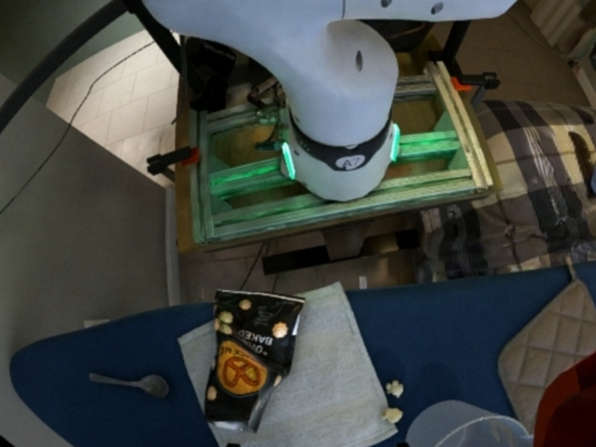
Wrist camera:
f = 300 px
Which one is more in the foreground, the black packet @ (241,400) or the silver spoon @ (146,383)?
black packet
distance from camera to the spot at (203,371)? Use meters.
0.347
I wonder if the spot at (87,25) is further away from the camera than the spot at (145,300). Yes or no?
no
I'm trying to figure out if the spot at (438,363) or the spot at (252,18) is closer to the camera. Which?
spot at (252,18)
